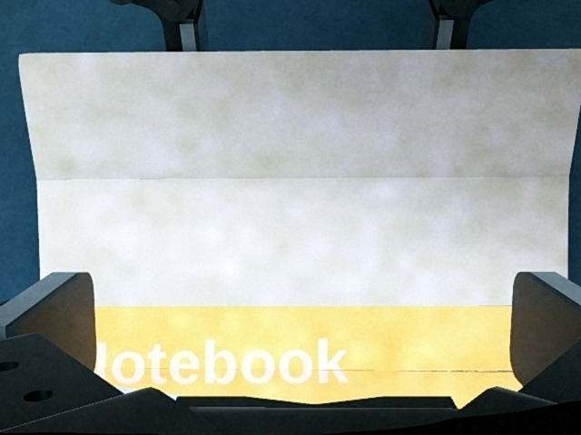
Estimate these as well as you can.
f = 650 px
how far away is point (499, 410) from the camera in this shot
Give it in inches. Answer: 1.9 inches
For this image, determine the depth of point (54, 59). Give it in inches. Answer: 9.5 inches
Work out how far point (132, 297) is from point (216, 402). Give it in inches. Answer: 7.8 inches
